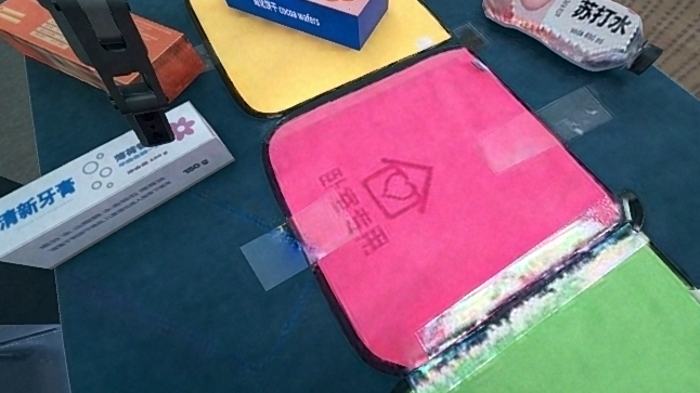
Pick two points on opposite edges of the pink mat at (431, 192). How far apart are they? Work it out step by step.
Actual size ≈ 29.9 cm
Edges: (361, 80), (505, 310)
Size in the image = √((505 − 361)² + (310 − 80)²) = 271 px
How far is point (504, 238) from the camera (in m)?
0.258
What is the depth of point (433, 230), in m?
0.261
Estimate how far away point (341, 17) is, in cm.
31.9
